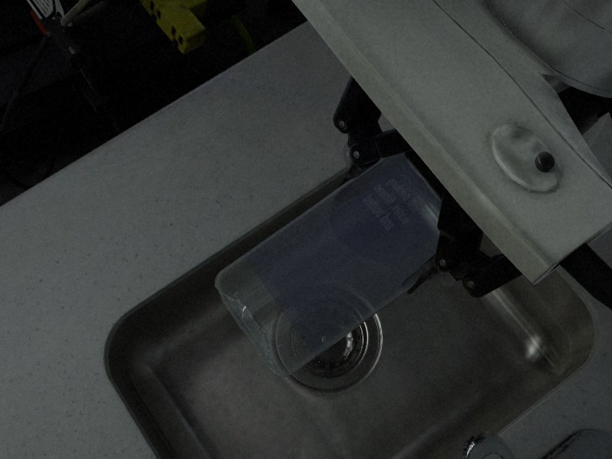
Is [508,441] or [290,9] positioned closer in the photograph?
[508,441]

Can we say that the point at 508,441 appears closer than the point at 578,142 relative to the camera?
No

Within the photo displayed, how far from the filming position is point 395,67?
215mm

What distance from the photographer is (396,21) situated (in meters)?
0.221

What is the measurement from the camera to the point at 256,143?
613mm

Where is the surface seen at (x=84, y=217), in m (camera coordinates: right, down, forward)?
(-0.201, -0.011, 0.589)

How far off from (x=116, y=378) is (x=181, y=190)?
19.0cm

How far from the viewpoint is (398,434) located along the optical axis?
681 mm

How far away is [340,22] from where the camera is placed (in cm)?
22.0

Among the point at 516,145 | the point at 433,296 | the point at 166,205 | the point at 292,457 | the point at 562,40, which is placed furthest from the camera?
the point at 433,296

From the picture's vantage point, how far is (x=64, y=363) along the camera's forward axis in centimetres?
55.2

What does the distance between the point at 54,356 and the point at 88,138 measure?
1.094 m

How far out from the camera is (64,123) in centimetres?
137.1

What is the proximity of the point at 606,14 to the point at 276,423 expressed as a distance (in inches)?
22.07

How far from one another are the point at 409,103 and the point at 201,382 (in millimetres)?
545

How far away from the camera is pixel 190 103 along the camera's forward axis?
0.624 m

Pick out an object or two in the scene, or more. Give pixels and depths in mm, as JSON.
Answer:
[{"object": "clear water bottle", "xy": [273, 293], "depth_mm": 343}]

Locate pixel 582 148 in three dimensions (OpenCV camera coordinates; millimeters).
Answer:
(89, -26, 208)
